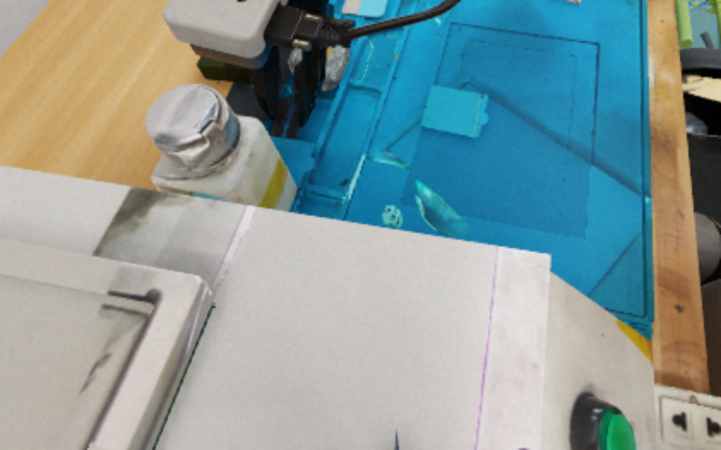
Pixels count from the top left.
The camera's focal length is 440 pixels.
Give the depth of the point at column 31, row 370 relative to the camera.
152 mm
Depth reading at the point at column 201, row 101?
226 mm
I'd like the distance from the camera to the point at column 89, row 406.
144 mm
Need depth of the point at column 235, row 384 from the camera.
161 mm
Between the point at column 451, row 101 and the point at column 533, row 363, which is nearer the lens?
the point at column 533, row 363
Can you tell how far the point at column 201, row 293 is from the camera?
155 mm
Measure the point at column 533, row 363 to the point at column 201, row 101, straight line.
193 mm
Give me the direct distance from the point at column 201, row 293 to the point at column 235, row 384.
35 mm
